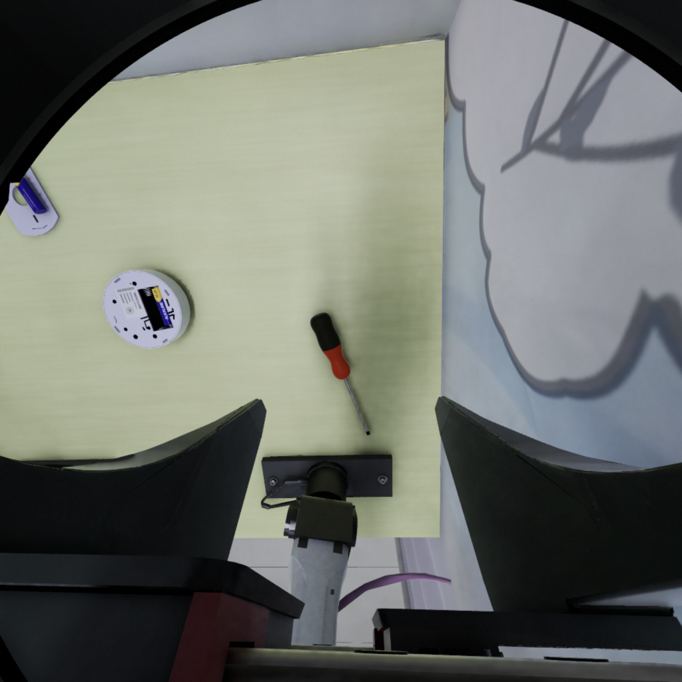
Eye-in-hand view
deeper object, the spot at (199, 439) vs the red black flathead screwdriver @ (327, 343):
The red black flathead screwdriver @ (327, 343).
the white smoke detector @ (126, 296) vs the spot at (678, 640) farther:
The white smoke detector @ (126, 296).
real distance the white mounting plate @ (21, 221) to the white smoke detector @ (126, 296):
174 mm.
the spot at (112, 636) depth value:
27 mm.
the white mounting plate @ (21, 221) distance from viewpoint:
390 mm.
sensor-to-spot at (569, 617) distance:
61 mm.
